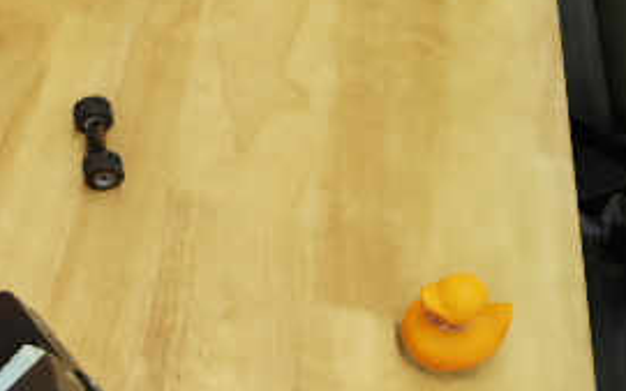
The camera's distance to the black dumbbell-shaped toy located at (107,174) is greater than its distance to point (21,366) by 27.4cm.
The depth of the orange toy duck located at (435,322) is 53.0cm.
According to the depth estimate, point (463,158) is 64.1cm from the camera.
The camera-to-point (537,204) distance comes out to 63.3cm.
